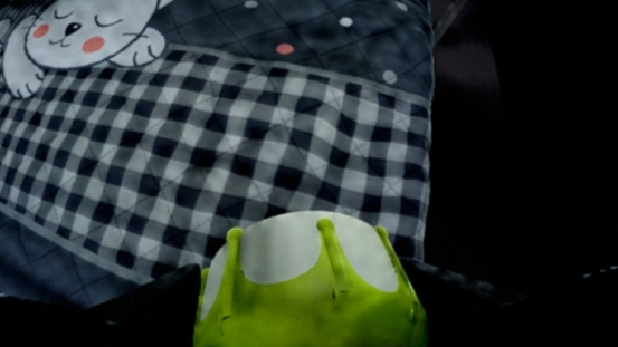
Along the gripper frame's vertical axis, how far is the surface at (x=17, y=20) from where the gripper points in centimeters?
18.4 cm up

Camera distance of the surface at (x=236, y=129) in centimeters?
13.9 cm

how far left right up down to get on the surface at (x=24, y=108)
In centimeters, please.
17.9 cm left / 8.1 cm up

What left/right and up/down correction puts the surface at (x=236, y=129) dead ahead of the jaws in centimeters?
2.8 cm left / 5.2 cm up

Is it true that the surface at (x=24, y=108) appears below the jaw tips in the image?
no

